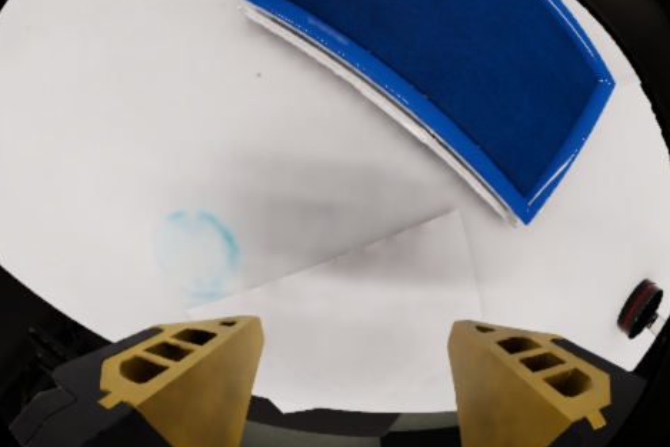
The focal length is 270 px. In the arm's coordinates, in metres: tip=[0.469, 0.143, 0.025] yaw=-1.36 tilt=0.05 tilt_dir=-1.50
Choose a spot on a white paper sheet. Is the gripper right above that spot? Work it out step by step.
White paper sheet: at (373, 290)
Going straight down, the gripper lands at: (352, 286)
Gap right in the picture ≈ 0.010 m
Gap up in the picture ≈ -0.002 m
Picture right, in the arm's axes = (cos(yaw), sin(yaw)) = (cos(-1.36), sin(-1.36)) = (0.209, -0.978)
Picture up, in the arm's axes = (-sin(yaw), cos(yaw)) = (0.978, 0.209)
Move = gap right × picture right + gap up × picture up = 0.010 × (0.209, -0.978) + (-0.002) × (0.978, 0.209) = (0.000, -0.010) m
Goal = tip + move = (0.469, 0.143) + (0.000, -0.010) = (0.469, 0.133) m
Length of the move = √(0.000² + (-0.010)²) = 0.010 m
Lined up (within 0.02 m)? 0.010 < 0.02, so yes
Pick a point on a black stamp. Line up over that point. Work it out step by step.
Black stamp: at (625, 330)
Going straight down, the gripper lands at: (352, 286)
Gap right in the picture ≈ 0.235 m
Gap up in the picture ≈ -0.071 m
Picture right, in the arm's axes = (cos(yaw), sin(yaw)) = (cos(-1.36), sin(-1.36)) = (0.209, -0.978)
Picture up, in the arm's axes = (-sin(yaw), cos(yaw)) = (0.978, 0.209)
Move = gap right × picture right + gap up × picture up = 0.235 × (0.209, -0.978) + (-0.071) × (0.978, 0.209) = (-0.020, -0.245) m
Goal = tip + move = (0.469, 0.143) + (-0.020, -0.245) = (0.449, -0.102) m
Length of the move = √((-0.020)² + (-0.245)²) = 0.246 m
Lined up before moving (within 0.02 m)? 0.246 ≥ 0.02, so no
